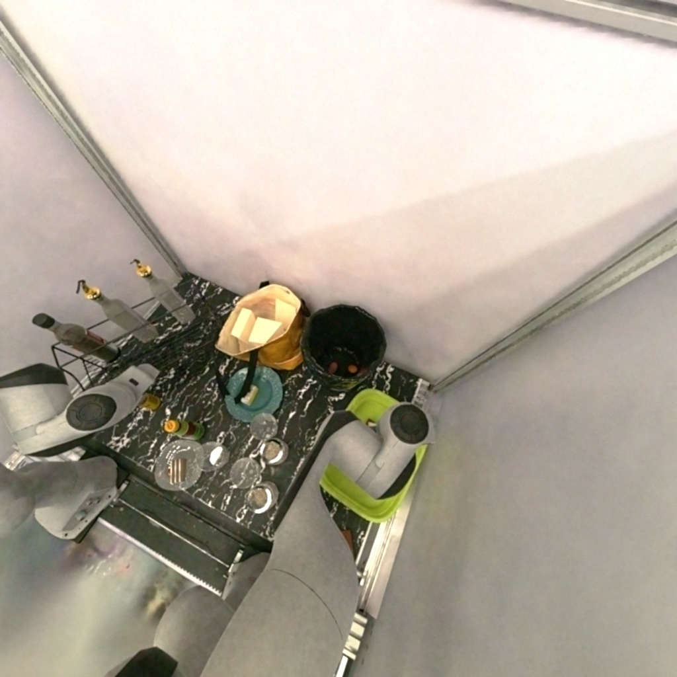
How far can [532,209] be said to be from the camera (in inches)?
16.76

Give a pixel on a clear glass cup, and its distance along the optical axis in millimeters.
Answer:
(263, 426), 959 millimeters

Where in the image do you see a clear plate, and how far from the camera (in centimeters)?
(182, 445), 92.2 centimeters

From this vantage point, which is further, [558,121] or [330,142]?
[330,142]

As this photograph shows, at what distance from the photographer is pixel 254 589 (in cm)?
28.0

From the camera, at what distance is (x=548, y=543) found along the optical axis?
1.214ft

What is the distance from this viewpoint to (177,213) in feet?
2.861

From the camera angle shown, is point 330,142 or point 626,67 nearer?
point 626,67

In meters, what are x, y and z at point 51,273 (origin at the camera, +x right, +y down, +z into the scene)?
(-0.843, -0.192, 0.805)

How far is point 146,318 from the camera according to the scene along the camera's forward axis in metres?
1.149

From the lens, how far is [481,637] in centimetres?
40.9

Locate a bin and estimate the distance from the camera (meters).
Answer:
[328, 329], 0.947 meters

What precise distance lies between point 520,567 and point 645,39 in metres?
0.631

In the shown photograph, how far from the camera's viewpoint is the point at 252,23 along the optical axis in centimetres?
37.8

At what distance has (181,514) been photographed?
0.849 metres

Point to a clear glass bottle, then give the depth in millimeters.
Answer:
[163,293], 805 millimeters

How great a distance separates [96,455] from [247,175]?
0.991 metres

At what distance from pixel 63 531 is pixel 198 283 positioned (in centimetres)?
90.7

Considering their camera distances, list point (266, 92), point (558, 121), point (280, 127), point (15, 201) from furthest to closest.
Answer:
point (15, 201)
point (280, 127)
point (266, 92)
point (558, 121)

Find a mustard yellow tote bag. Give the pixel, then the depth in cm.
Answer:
(274, 335), 94.1 cm

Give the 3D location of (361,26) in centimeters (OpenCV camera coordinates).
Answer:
(2.8, -38.2, 33.4)

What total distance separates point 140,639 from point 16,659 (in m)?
0.301

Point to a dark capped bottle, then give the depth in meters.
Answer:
(78, 334), 0.750 meters
